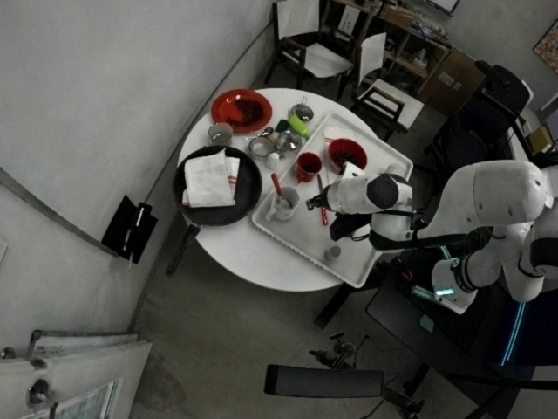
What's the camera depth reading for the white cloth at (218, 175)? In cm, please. I'd say 85.9 cm.
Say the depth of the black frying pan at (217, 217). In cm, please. That's 89.2 cm.
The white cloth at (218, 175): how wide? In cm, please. Maybe 17.3 cm.
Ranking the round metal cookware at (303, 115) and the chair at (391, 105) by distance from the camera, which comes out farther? It's the chair.
